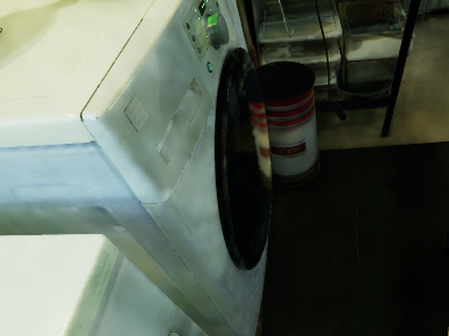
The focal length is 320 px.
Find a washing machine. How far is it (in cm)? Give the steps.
Position in the image: (245, 112)
Endpoints: (237, 47), (248, 269)
Span in the image = √((248 - 237)² + (269 - 47)²) = 222 px
Physical span ≈ 49.1 cm
Depth = focal length × physical span / span in the image = 320 × 49.1 / 222 = 70.8 cm
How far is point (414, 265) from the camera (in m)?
1.20
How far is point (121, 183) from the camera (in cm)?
41.8
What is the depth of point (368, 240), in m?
1.29
